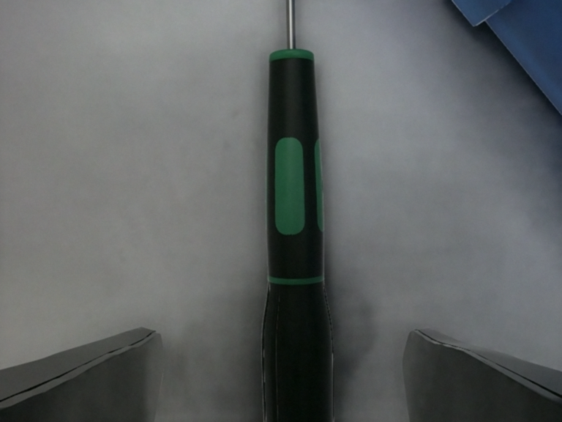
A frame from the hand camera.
Input: Would the tool's pointing direction hit within 40 millimeters of point <347, 278>?
Output: Yes.
Input: Determine whether point <85, 83> is within 90 millimeters of the end-effector fingertips.
Output: Yes.
Input: Does the end effector have to travel left to line up with point <94, 53>?
Output: Yes.
